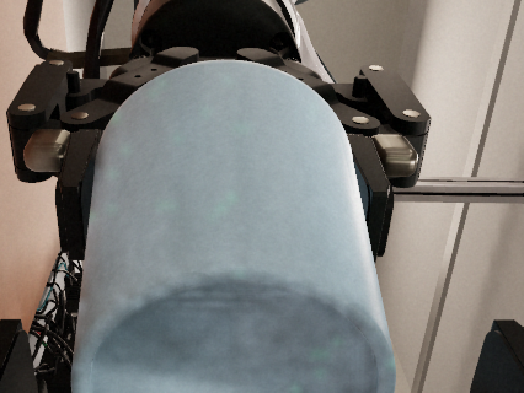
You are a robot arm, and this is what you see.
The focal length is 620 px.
The spot at pixel (x=134, y=77) sideways from the fingers: how far in m? No need to be exact. Answer in JSON. Use signs: + is right.
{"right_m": -0.03}
For alignment with the spot at pixel (x=96, y=37), how should the TCP move across and up or down in its own frame in m? No need to be exact. Answer in JSON. Count right and up as positive.
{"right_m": -0.06, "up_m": 0.01}
Is the spot at pixel (x=246, y=11) at a distance of less than 0.078 metres from the tips of the gripper fingers? Answer in JSON.
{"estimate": false}
How much approach distance remains between the fingertips and the spot at pixel (x=134, y=77) in m? No need to be exact. Answer in JSON.
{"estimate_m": 0.10}
